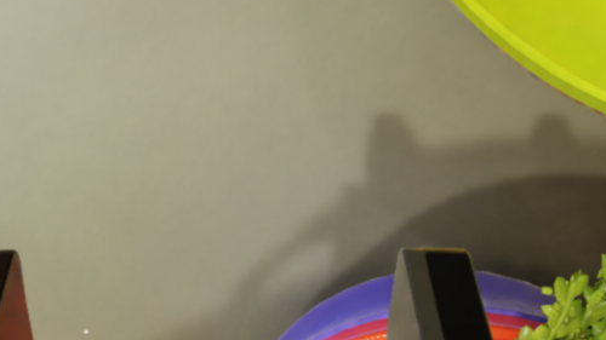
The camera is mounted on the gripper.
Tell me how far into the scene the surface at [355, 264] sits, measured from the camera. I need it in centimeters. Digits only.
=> 30.9
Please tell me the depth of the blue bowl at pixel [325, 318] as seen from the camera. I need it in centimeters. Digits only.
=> 28.5
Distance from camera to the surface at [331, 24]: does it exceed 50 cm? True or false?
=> false
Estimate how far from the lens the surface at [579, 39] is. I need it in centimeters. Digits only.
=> 21.2
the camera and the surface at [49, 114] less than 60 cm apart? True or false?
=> true
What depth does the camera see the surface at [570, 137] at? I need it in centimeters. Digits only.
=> 28.6
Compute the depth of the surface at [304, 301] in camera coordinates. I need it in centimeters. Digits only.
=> 31.6
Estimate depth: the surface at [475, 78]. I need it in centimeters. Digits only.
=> 27.9
